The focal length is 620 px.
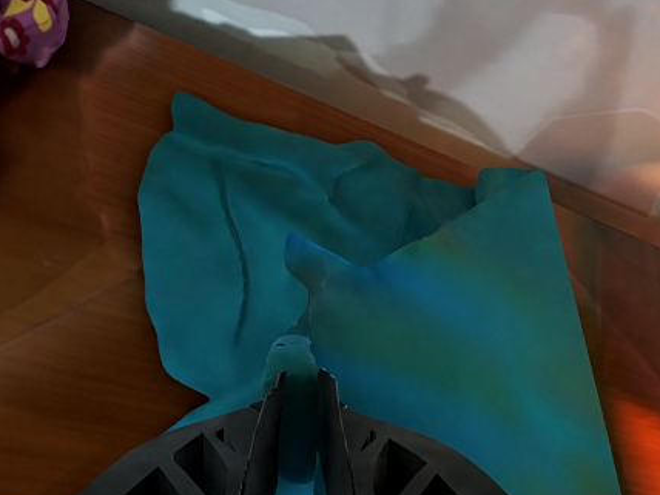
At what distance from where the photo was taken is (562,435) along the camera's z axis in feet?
0.550

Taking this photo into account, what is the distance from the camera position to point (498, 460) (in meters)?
0.148

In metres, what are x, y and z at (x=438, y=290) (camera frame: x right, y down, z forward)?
(0.029, 0.012, 0.165)

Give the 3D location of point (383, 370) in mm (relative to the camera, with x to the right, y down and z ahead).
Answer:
(12, 29, 142)

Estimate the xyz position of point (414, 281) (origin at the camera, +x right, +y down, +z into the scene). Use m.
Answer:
(0.022, 0.009, 0.161)

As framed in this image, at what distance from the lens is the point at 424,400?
0.144 m

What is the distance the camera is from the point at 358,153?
0.335 meters

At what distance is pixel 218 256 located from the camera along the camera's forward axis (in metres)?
0.257

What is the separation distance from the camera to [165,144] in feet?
0.906

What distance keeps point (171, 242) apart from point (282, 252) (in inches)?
1.94

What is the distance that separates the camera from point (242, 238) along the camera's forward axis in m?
0.269

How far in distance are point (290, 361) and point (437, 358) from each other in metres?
0.054

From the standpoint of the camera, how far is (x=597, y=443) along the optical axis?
0.577 ft

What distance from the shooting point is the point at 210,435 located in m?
0.090
